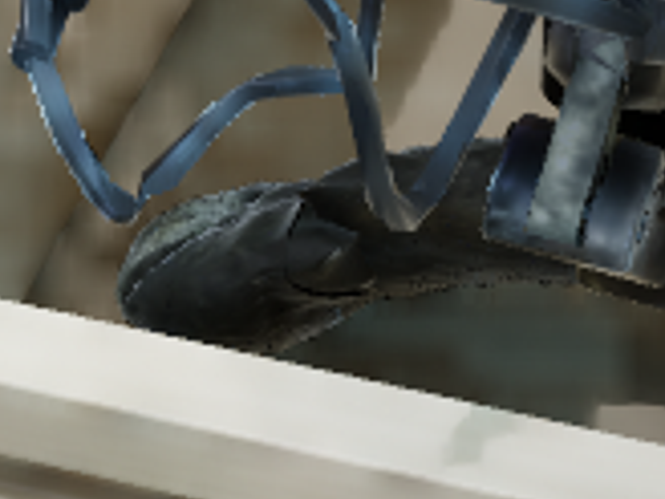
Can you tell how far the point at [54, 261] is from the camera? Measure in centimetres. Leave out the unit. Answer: 109.7
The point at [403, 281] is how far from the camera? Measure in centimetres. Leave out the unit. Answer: 103.0
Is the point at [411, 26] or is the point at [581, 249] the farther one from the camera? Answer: point at [411, 26]
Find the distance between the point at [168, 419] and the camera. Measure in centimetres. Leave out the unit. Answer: 90.8
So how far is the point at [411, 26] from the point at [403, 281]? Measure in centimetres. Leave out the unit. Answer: 12.0
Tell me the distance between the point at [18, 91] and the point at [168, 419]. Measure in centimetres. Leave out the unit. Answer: 17.3
